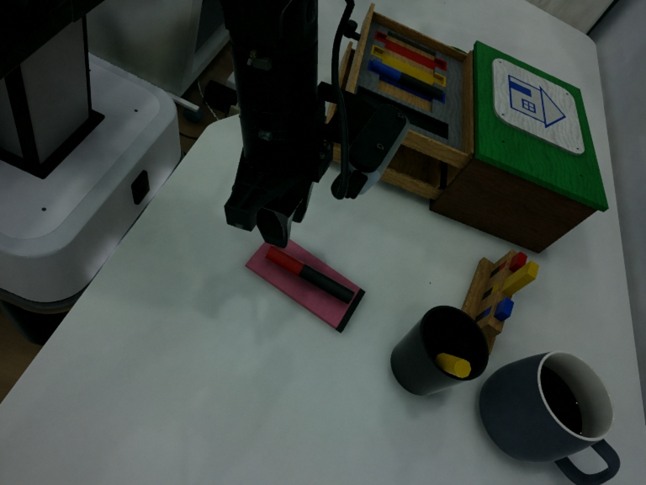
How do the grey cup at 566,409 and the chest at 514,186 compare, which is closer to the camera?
The grey cup.
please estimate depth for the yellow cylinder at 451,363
39.0 cm.
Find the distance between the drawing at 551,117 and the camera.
60.4 cm.
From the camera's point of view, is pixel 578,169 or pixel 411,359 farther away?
Pixel 578,169.
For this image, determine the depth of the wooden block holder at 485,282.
56.0 cm.
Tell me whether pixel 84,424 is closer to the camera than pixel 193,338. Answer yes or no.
Yes.
